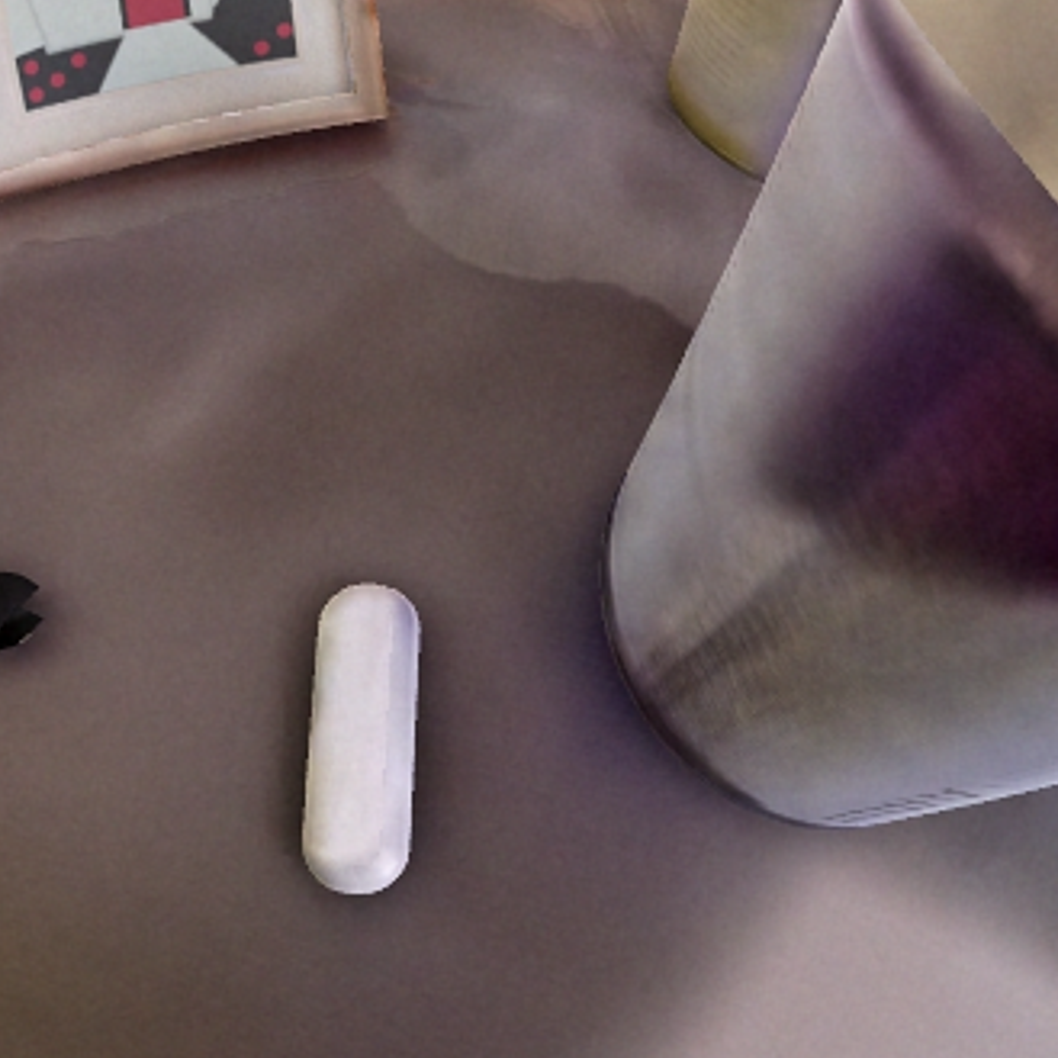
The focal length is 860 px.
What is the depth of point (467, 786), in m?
0.193
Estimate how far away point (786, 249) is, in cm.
9.8
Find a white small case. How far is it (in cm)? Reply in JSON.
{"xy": [352, 747], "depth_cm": 17.9}
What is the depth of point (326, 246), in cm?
24.9
